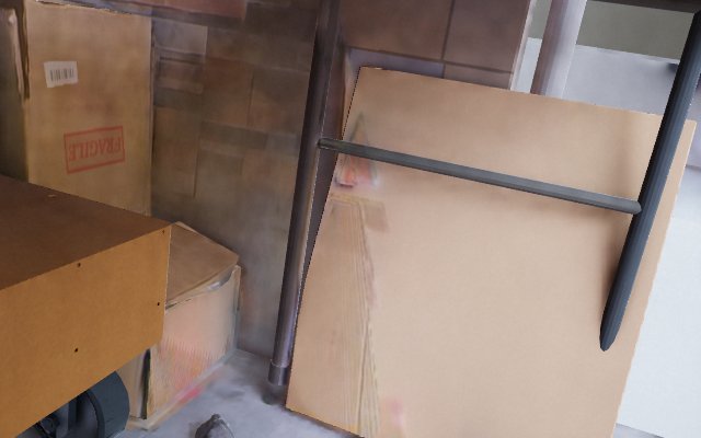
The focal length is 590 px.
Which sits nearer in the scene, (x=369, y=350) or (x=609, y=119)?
(x=609, y=119)

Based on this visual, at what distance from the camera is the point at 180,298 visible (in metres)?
0.83

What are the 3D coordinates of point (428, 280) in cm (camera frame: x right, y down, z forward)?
(11.4, 9.0, 85.7)

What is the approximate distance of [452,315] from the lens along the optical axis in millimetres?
845

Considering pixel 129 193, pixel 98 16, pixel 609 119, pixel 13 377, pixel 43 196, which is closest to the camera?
pixel 13 377

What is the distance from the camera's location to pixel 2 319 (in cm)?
50.0

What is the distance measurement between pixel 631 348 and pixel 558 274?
0.431ft

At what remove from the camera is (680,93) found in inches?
27.03

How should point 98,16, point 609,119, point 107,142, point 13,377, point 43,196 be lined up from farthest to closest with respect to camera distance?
1. point 107,142
2. point 98,16
3. point 609,119
4. point 43,196
5. point 13,377

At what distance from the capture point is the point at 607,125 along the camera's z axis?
0.78 metres

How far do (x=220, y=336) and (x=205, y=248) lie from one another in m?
0.15

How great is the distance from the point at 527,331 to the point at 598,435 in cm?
16.1

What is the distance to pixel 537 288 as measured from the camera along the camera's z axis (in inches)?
31.87

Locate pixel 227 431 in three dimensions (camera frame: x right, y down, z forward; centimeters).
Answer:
(-17.0, 29.4, 81.3)

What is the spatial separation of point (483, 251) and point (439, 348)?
0.508ft

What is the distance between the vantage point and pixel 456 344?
2.767 feet

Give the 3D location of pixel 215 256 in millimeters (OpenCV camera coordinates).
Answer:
(-227, 63, 986)

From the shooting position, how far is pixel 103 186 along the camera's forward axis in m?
0.94

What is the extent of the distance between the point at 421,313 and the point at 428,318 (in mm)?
13

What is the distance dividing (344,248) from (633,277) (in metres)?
0.40

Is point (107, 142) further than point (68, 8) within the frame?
Yes

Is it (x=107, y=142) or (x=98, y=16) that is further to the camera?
(x=107, y=142)

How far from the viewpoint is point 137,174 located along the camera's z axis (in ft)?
3.31
